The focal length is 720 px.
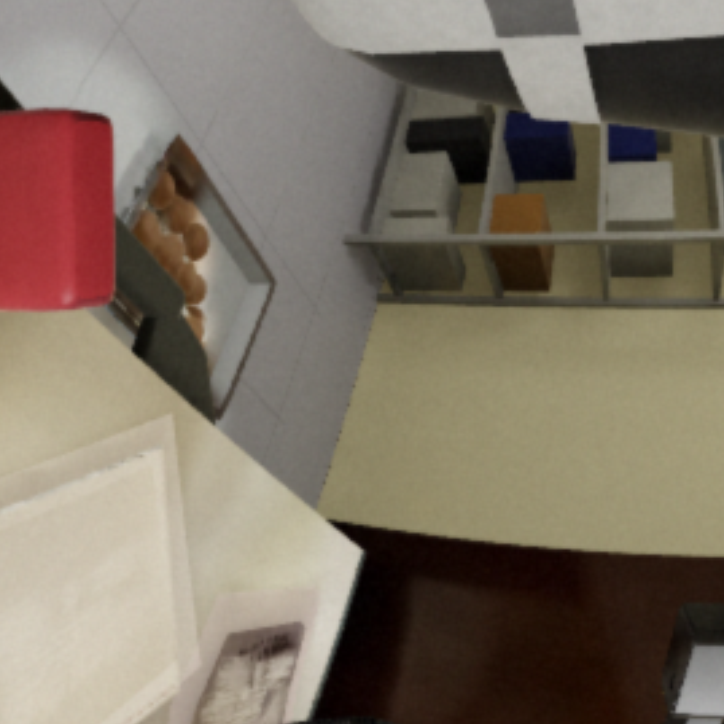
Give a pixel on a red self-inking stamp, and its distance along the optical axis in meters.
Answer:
(55, 200), 0.207 meters

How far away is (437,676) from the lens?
2.246ft

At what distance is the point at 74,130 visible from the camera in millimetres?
204

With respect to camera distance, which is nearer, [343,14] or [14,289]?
[343,14]

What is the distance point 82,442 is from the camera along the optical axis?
1.123 ft

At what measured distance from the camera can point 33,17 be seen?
122.5cm

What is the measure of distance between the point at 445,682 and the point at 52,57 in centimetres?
133.2

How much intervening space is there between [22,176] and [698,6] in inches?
8.11

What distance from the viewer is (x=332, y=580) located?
646 millimetres

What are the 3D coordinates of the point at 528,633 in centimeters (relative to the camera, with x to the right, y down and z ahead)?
(17.0, 27.1, 67.8)

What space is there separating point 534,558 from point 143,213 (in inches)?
46.64

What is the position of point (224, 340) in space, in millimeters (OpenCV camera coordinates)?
(-379, -58, 1987)

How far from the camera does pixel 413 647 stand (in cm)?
70.8

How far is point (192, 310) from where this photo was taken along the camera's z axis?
5.763 ft

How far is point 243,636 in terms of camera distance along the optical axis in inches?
19.73

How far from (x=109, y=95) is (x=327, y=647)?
4.253ft
